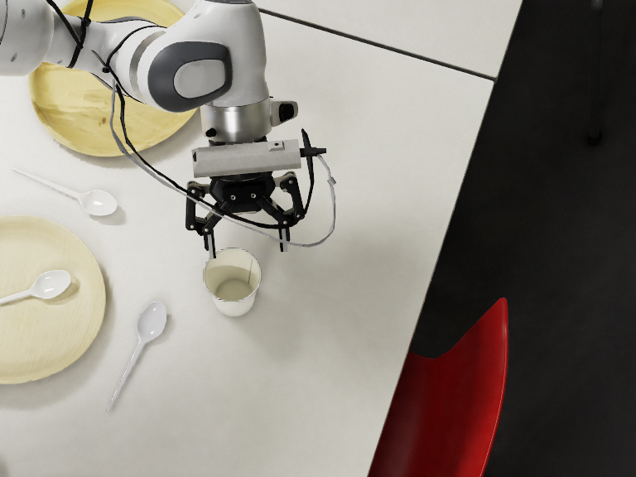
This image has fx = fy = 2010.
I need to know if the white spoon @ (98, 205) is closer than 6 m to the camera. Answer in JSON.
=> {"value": true}
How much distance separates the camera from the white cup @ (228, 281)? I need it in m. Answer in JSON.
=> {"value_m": 2.70}
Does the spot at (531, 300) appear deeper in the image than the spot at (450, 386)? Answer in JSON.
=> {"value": true}
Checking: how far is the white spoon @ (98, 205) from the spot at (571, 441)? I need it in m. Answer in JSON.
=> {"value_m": 1.06}
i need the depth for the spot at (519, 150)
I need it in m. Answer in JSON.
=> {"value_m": 3.60}
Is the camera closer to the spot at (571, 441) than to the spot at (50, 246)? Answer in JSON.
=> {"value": false}
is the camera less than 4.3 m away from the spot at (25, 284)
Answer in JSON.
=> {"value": true}
